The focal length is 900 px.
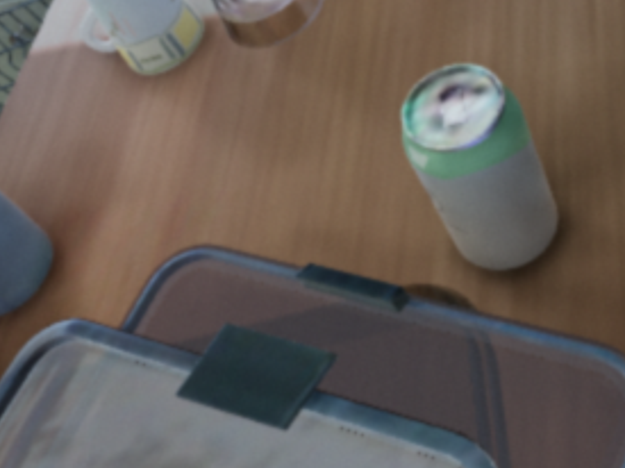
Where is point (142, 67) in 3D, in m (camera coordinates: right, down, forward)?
(-0.137, -0.135, 0.733)

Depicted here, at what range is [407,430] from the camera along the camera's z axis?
0.40 m

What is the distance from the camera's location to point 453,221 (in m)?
0.48

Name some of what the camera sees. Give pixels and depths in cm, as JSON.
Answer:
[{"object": "drink can", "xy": [482, 146], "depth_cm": 42.6}]

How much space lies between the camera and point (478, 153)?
427 mm

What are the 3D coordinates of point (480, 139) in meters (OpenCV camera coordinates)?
(0.080, -0.045, 0.422)

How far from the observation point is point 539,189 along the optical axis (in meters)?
0.47

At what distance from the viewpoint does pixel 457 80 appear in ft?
1.47

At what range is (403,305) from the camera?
0.46 meters

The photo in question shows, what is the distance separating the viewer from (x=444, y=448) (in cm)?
39.3

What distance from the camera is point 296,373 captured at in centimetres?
43.8
